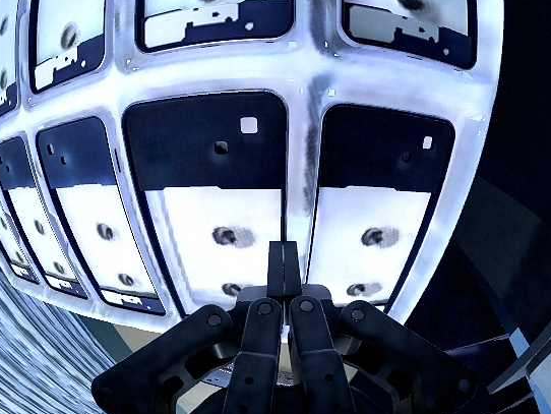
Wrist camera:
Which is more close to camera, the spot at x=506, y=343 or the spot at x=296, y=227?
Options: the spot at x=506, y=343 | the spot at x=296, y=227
the spot at x=296, y=227
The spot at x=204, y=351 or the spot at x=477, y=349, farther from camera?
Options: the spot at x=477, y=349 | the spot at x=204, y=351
the spot at x=477, y=349
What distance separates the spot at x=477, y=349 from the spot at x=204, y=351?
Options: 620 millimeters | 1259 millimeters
620 millimeters
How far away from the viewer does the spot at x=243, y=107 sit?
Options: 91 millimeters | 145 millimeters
91 millimeters
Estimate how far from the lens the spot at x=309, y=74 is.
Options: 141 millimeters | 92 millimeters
92 millimeters
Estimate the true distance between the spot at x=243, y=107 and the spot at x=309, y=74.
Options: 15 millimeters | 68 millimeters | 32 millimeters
32 millimeters
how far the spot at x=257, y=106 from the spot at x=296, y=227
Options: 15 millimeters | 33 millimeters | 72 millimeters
72 millimeters
